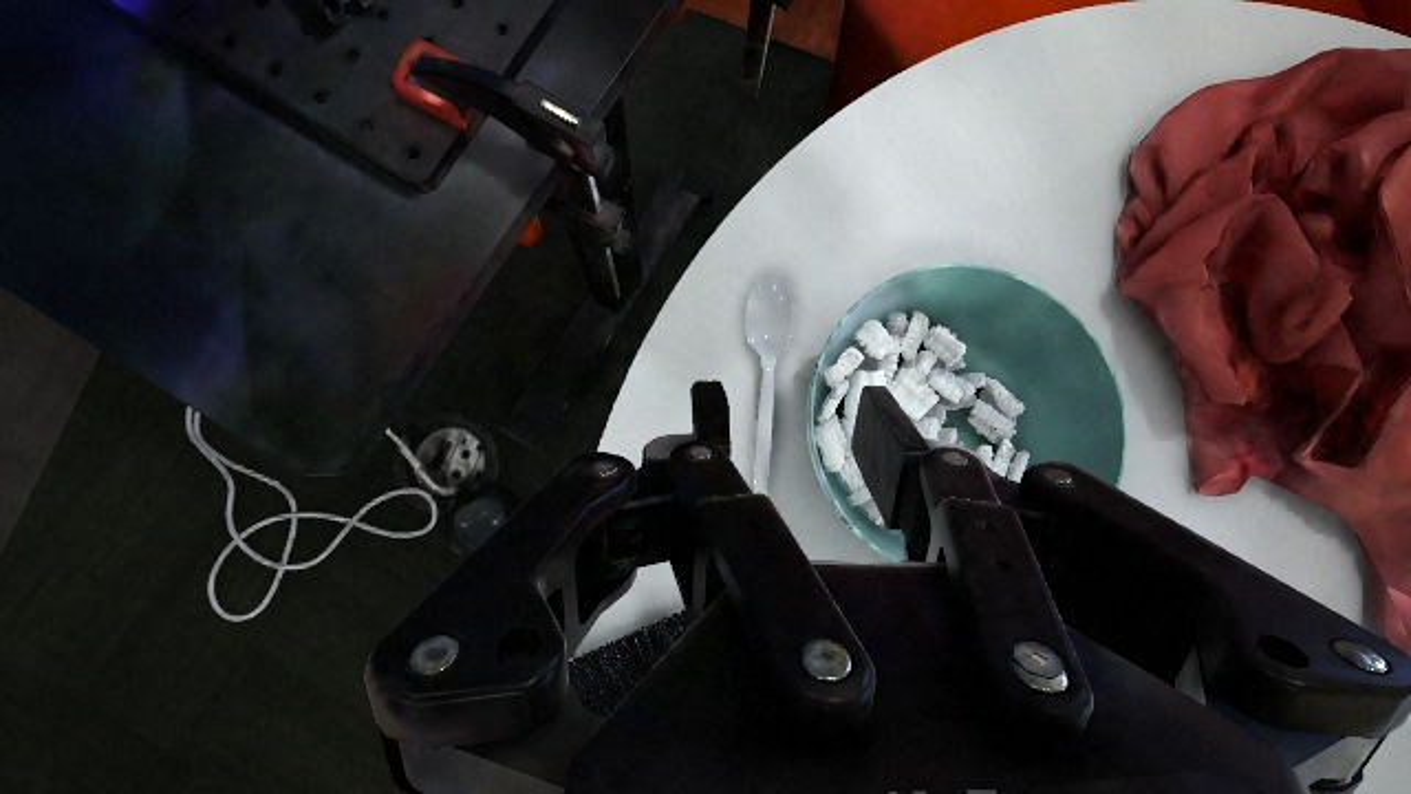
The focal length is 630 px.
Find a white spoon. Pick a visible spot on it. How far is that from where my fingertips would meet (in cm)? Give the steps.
Where the fingertips would meet: pixel (788, 410), depth ≈ 17.3 cm
White spoon: pixel (774, 309), depth ≈ 39.5 cm
Ahead = object depth − fingertip depth = 39.5 − 17.3 = 22.2 cm
Right of the fingertips ≈ 2.1 cm
Down from the fingertips ≈ -5.8 cm
Straight-line distance = √(ahead² + right² + down²) = √(22.2² + 2.1² + (-5.8)²) = 23.0 cm
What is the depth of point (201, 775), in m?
1.012
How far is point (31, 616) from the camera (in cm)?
102.3
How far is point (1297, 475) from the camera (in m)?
0.389
